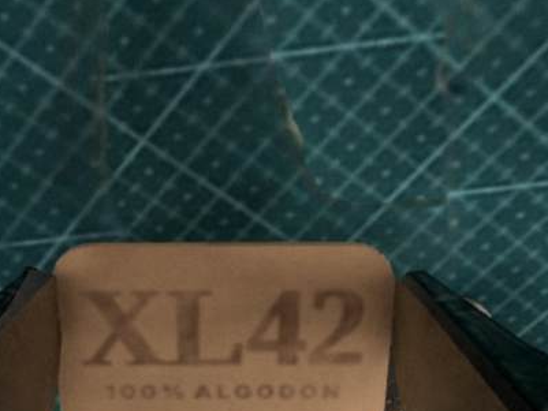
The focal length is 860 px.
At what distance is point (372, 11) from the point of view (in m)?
0.16

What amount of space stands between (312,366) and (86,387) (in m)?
0.04

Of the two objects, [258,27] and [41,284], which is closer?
[41,284]

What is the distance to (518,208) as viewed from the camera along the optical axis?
188mm

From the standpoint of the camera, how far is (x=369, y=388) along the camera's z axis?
0.511ft

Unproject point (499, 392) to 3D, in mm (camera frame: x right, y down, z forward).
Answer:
(25, 20, 96)

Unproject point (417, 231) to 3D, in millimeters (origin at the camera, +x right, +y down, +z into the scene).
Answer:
(31, 6, 190)

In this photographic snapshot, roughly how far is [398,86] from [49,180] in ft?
0.24

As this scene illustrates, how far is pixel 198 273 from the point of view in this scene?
146 mm

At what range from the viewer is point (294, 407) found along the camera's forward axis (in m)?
0.16

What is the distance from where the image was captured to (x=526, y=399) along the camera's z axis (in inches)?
3.64

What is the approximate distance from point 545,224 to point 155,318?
9.1cm

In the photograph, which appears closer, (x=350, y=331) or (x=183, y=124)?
(x=350, y=331)

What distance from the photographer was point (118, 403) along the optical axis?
0.15 metres

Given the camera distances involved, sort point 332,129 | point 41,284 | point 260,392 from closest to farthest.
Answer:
point 41,284
point 260,392
point 332,129

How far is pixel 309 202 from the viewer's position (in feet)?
0.60

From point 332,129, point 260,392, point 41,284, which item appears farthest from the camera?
point 332,129

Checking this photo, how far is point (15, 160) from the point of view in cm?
17.4

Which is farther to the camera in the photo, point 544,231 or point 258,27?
point 544,231

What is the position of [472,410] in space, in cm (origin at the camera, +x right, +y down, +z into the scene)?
(2.4, 2.5, 10.5)

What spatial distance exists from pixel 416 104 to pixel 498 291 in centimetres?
5.2

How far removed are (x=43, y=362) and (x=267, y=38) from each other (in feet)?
0.24

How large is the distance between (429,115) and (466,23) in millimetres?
19
